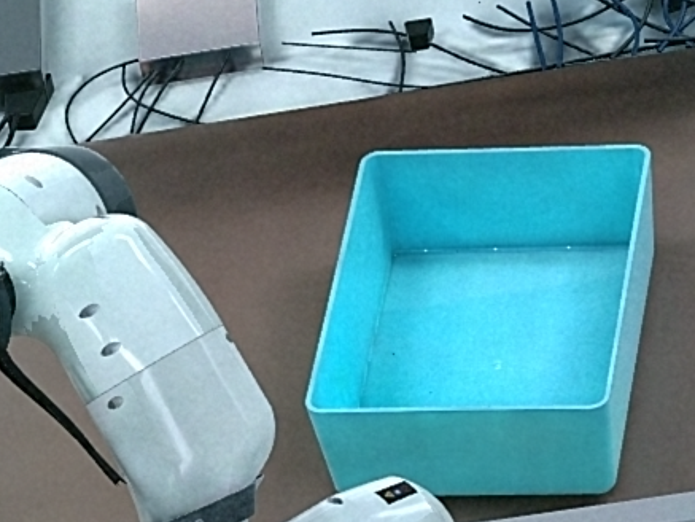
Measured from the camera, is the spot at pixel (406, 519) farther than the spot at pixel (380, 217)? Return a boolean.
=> False
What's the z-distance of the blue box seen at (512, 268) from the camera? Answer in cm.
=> 459 cm
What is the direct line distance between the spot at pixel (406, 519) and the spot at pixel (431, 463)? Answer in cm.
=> 58 cm
